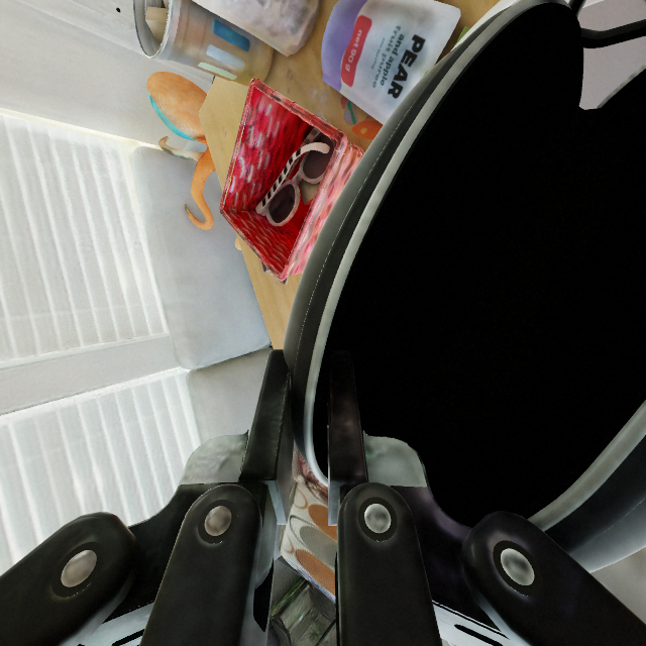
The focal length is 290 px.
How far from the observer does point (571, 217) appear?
3.29 inches

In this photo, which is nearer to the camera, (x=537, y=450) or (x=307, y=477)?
(x=537, y=450)

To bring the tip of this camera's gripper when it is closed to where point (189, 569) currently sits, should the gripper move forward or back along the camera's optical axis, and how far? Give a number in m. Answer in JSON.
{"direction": "back", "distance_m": 0.049}

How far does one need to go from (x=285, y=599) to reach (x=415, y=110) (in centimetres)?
197.2

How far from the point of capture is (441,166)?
0.365 feet

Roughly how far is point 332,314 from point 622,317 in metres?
0.089

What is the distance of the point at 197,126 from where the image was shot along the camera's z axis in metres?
0.922

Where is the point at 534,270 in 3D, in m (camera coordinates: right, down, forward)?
(0.059, -0.015, 0.082)

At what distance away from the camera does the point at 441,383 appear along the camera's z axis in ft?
0.267

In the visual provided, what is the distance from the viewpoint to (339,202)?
0.073 m

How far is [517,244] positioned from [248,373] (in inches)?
49.91

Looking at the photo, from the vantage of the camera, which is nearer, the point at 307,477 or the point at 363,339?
the point at 363,339

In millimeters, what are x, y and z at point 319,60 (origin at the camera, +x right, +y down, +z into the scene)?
(-4, -277, 308)

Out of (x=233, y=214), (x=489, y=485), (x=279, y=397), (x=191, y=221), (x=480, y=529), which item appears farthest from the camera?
(x=191, y=221)

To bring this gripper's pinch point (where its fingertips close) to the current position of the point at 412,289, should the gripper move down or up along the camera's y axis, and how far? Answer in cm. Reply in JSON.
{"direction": "up", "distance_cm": 2.7}

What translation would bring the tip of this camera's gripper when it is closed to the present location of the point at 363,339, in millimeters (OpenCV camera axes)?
(19, -9, 24)

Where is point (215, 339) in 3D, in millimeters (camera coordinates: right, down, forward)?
(-440, 68, 1199)

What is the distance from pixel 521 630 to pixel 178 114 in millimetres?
1179

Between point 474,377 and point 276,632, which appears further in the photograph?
point 276,632

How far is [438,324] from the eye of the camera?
0.286 feet

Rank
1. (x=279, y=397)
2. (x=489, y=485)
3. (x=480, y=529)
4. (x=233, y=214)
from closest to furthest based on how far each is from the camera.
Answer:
(x=480, y=529)
(x=279, y=397)
(x=489, y=485)
(x=233, y=214)

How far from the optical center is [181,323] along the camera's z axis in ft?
3.737

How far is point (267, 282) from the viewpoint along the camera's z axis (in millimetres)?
435

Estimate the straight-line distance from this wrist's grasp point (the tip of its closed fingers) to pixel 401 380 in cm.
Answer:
2.8

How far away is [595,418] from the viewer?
0.251 feet

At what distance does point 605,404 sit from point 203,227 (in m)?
1.241

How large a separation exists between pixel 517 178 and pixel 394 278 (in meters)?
0.047
